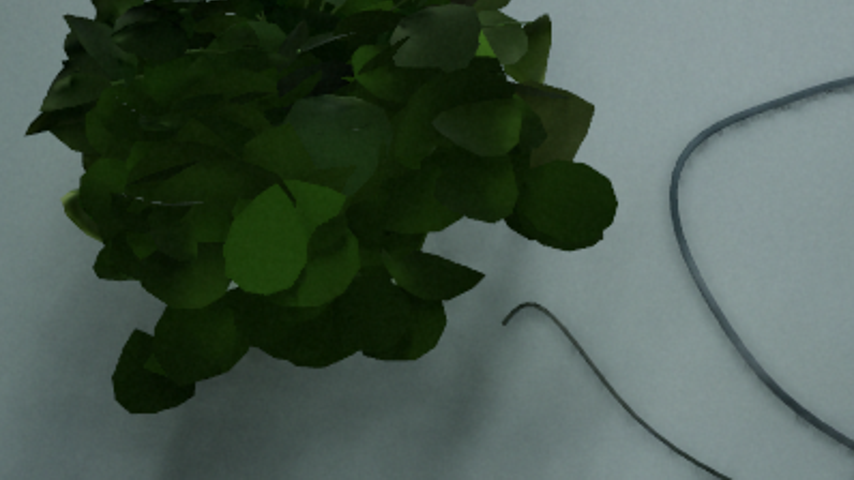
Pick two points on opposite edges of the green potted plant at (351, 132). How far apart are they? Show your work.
Actual span ~ 32.5 cm
Edge pixels: (78, 227), (546, 65)
Apparent span = sqrt((546 - 78)**2 + (227 - 65)**2) = 495 px
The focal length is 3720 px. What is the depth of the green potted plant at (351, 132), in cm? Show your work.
Distance from the camera = focal length * actual span / apparent span = 3720 * 32.5 / 495 = 244.2 cm
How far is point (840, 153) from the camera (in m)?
2.557
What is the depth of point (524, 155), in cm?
225.5
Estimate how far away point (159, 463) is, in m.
2.380
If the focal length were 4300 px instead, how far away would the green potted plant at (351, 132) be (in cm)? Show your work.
Distance from the camera = focal length * actual span / apparent span = 4300 * 32.5 / 495 = 282.3 cm
